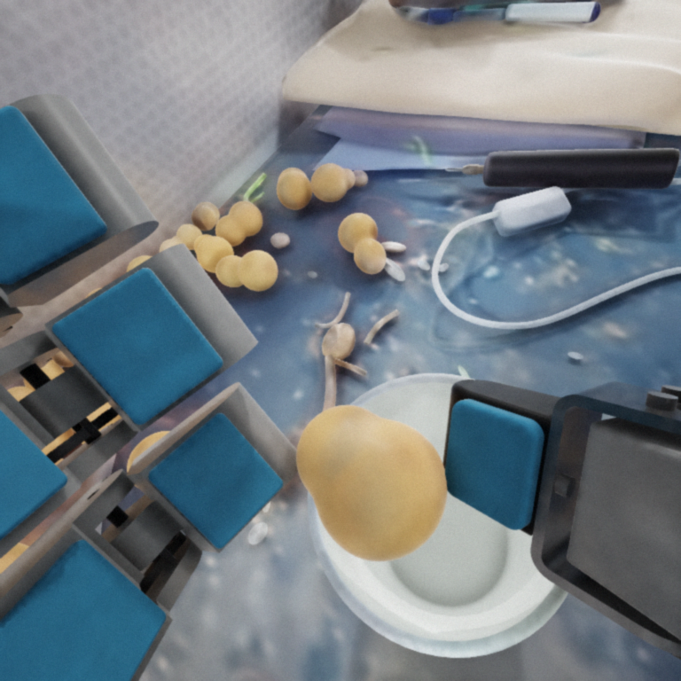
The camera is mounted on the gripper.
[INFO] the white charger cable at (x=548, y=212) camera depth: 242 mm
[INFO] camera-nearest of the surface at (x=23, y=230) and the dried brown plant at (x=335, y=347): the surface at (x=23, y=230)
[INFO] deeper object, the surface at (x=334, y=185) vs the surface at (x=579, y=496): the surface at (x=334, y=185)
